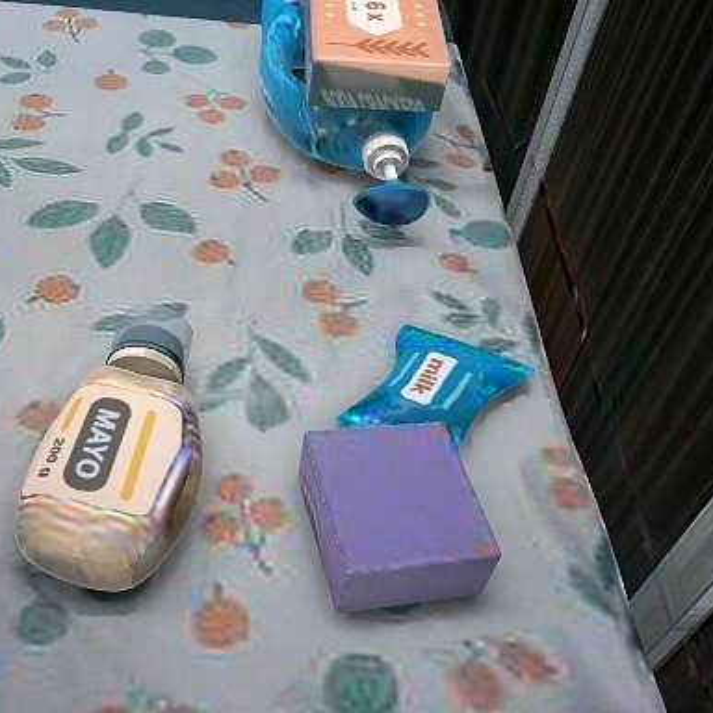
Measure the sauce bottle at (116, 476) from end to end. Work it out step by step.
Physical span ≈ 12.5 cm
Edge pixels: (64, 580), (174, 362)
Span in pixels = √((174 - 64)² + (580 - 362)²) = 244 px
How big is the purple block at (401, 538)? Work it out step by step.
Physical span ≈ 8.6 cm
Edge pixels: (387, 425), (410, 603)
Span in pixels = √((410 - 387)² + (603 - 425)²) = 179 px
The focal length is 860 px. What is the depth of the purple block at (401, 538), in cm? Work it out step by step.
Distance from the camera = focal length · physical span / span in pixels = 860 · 8.6 / 179 = 41.3 cm
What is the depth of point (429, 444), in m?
0.428
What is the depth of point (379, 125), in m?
0.602
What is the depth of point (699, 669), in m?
0.688
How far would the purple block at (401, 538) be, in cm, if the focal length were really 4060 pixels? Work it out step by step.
Distance from the camera = focal length · physical span / span in pixels = 4060 · 8.6 / 179 = 195.1 cm
